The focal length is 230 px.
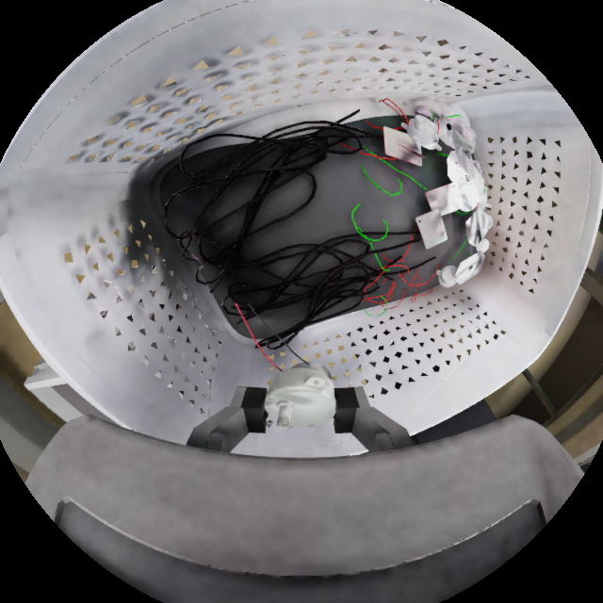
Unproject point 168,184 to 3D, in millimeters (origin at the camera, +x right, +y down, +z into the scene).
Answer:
(-156, -137, 212)

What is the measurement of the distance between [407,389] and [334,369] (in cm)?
10.6

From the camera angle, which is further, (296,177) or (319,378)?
(296,177)

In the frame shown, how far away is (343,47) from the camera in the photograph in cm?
8.0

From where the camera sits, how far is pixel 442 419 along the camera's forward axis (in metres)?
0.212

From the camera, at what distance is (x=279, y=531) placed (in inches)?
1.35

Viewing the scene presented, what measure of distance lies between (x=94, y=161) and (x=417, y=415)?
0.406 meters

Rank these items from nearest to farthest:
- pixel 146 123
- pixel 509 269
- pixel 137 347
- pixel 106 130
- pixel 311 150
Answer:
pixel 106 130, pixel 146 123, pixel 137 347, pixel 311 150, pixel 509 269

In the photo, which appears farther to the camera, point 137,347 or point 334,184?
point 334,184

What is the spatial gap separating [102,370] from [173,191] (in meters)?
0.201

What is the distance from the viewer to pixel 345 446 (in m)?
0.228

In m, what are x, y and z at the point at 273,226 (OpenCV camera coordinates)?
(-0.029, -0.078, 0.228)

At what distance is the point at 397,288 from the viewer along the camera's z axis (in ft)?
1.069

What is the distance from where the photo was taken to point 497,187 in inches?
8.39

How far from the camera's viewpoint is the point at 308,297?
273mm

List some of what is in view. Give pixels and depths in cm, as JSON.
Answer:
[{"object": "small white round motor", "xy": [305, 391], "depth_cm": 9.4}, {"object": "white plastic basket", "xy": [42, 298], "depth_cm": 8.4}]

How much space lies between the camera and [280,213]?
22.5cm

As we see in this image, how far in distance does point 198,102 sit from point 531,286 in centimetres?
44.1
